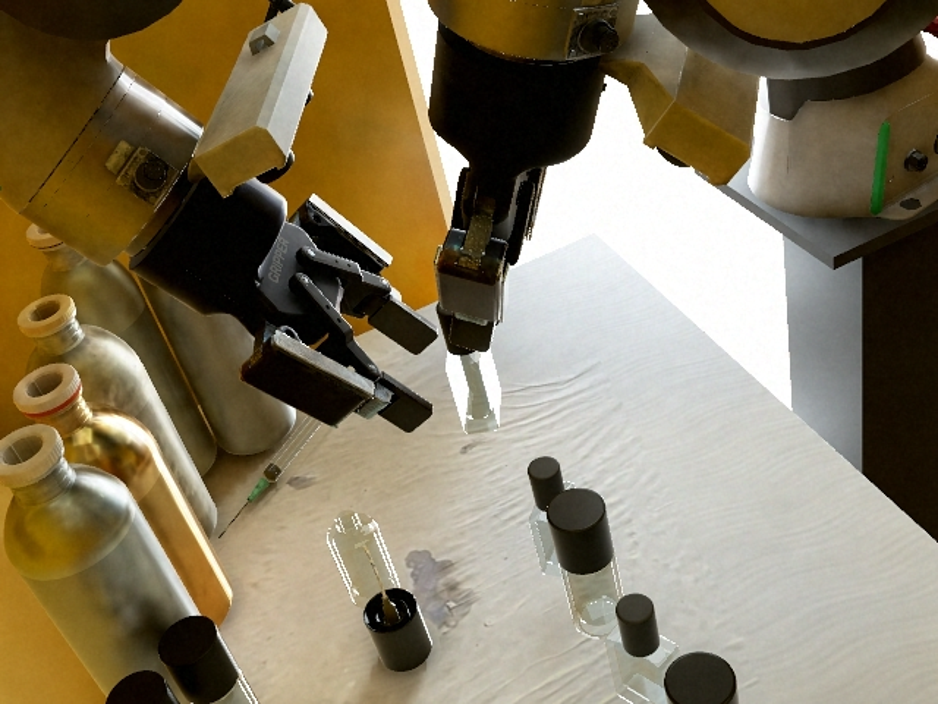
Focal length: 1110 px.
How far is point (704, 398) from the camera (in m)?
0.771
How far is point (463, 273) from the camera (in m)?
0.481
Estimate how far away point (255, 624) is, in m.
0.699
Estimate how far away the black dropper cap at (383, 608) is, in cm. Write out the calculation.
Real span: about 3.2 cm
Endpoints: (363, 616), (414, 596)
Apparent span = sqrt((414 - 363)^2 + (616 - 596)^2) = 55 px
Distance = focal length * real span / apparent span = 1110 * 3.2 / 55 = 64.6 cm
